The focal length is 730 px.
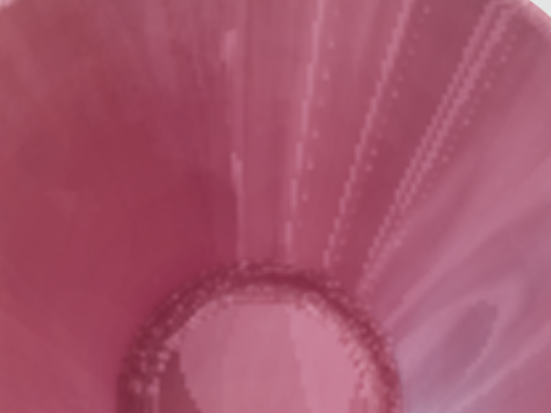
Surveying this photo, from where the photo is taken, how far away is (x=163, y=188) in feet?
0.394

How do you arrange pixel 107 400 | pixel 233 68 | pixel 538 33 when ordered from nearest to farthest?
pixel 538 33
pixel 233 68
pixel 107 400

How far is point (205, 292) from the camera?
14.8cm

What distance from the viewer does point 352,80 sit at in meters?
0.104

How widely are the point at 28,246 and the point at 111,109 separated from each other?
0.072 feet

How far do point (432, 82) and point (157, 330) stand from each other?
0.076 m

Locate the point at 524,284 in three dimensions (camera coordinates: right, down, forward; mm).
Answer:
(31, 10, 91)

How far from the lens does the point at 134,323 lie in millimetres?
138

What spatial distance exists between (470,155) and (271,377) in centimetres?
6.4

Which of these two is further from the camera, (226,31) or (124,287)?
(124,287)

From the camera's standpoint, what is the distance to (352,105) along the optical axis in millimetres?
108

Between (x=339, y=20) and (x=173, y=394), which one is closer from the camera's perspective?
(x=339, y=20)

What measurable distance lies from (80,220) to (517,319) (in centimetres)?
6.3

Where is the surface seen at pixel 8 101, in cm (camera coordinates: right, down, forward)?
(-3.2, -1.3, 8.6)

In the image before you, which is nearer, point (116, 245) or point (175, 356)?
point (116, 245)

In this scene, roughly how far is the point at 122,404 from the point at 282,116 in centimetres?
6.3

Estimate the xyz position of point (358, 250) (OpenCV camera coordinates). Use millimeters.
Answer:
(15, 8, 133)

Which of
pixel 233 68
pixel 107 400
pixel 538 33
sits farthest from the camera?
pixel 107 400

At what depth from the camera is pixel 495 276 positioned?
0.325ft

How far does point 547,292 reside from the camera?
86 millimetres

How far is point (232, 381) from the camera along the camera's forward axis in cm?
14.0

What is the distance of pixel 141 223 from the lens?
0.123m

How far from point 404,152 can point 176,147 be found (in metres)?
0.035
